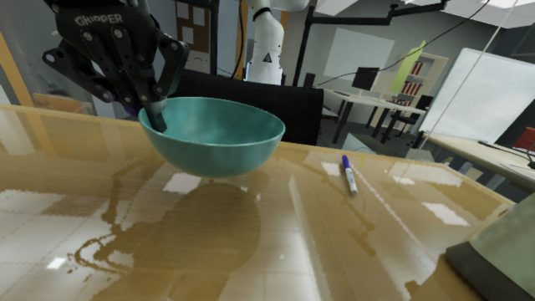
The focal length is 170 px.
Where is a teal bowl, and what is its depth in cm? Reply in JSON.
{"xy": [209, 150], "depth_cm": 14.6}
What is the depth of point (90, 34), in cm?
14.8
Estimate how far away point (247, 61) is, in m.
1.495
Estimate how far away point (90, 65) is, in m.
0.179
